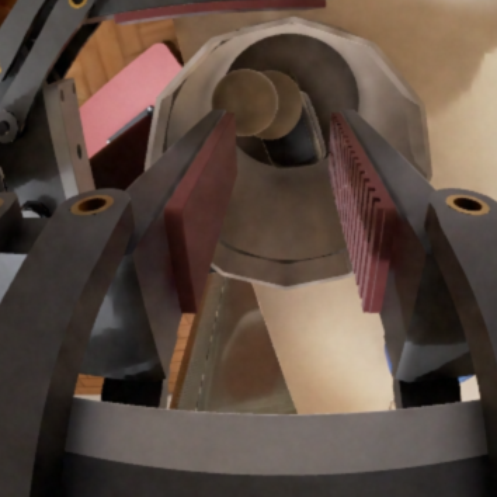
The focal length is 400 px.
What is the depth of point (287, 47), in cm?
16.7
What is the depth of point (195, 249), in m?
0.07
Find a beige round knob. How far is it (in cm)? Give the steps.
Position in the image: (274, 96)
Edge pixels: (254, 136), (258, 71)
Size in pixels = sqrt((258 - 254)**2 + (136 - 71)**2) = 65 px
Physical size ~ 2.4 cm
Distance from the camera = focal length * physical size / size in pixels = 400 * 2.4 / 65 = 14.8 cm
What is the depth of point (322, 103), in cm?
18.0
